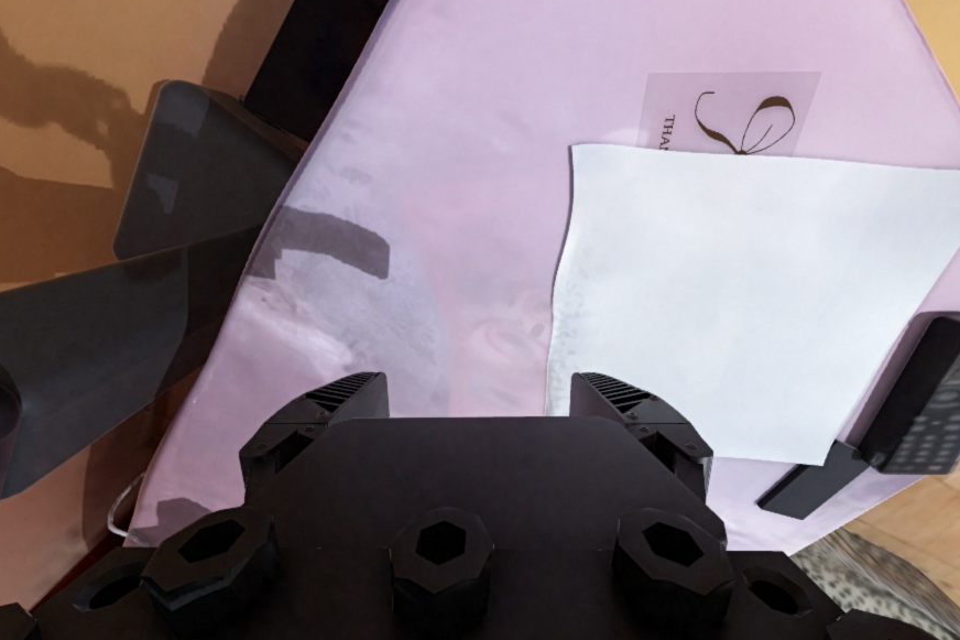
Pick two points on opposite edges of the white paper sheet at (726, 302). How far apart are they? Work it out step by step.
Real span: about 35.9 cm
Edges: (554, 288), (910, 318)
Apparent span = sqrt((910 - 554)^2 + (318 - 288)^2) = 357 px
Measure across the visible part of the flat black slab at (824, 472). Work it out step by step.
Real span: about 12.9 cm
Edges: (774, 513), (856, 448)
Apparent span = sqrt((856 - 774)^2 + (513 - 448)^2) = 105 px
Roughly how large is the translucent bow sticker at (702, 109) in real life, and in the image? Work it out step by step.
Real span: about 12.9 cm
Edges: (642, 107), (806, 114)
Apparent span = sqrt((806 - 642)^2 + (114 - 107)^2) = 164 px
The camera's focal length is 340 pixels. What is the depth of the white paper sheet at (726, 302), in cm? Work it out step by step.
Distance from the camera = focal length * real span / apparent span = 340 * 35.9 / 357 = 34.2 cm
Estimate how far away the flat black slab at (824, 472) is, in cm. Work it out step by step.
Distance from the camera = focal length * real span / apparent span = 340 * 12.9 / 105 = 41.8 cm
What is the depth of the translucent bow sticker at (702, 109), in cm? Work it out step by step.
Distance from the camera = focal length * real span / apparent span = 340 * 12.9 / 164 = 26.7 cm
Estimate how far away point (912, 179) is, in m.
0.29
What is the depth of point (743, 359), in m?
0.36
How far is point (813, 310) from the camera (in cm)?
34.0
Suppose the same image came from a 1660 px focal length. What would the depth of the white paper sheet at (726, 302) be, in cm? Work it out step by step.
Distance from the camera = focal length * real span / apparent span = 1660 * 35.9 / 357 = 166.9 cm
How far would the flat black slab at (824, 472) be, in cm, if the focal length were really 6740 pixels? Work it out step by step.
Distance from the camera = focal length * real span / apparent span = 6740 * 12.9 / 105 = 828.1 cm
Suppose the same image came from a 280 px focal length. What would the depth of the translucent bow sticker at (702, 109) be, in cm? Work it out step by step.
Distance from the camera = focal length * real span / apparent span = 280 * 12.9 / 164 = 22.0 cm
